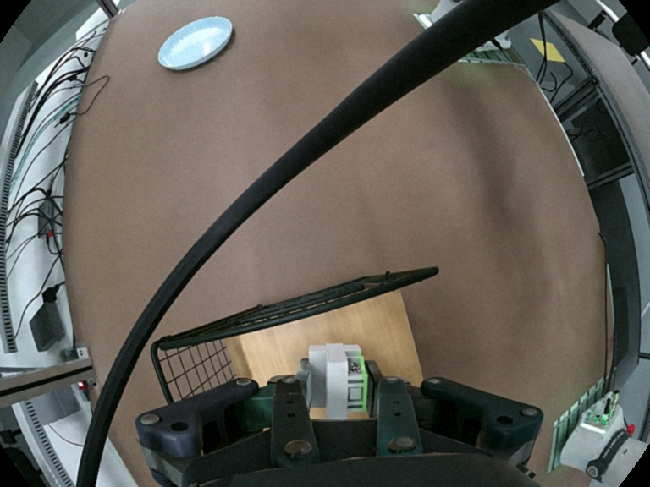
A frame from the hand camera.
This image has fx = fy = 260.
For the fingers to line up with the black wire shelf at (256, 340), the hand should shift 6 cm to the left.
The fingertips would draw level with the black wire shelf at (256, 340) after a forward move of 5 cm.
